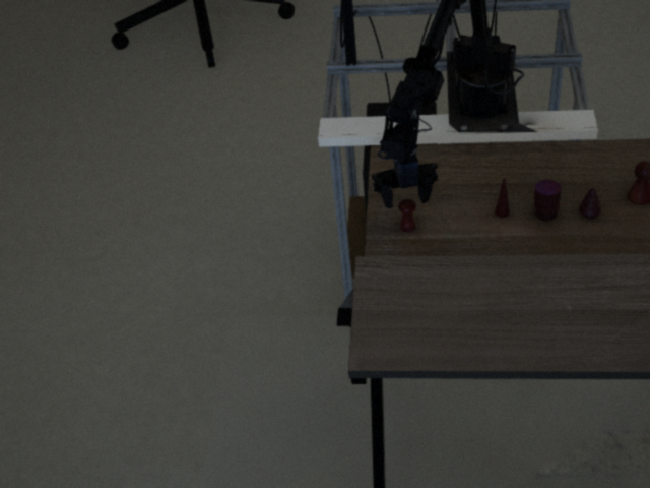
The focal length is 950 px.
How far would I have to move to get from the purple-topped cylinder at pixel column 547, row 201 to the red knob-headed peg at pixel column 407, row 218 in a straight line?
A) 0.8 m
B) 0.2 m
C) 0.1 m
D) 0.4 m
B) 0.2 m
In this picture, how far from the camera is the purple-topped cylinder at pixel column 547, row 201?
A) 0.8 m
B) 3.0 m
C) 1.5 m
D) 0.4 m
C) 1.5 m
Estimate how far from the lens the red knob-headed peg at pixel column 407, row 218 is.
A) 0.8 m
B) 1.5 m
B) 1.5 m
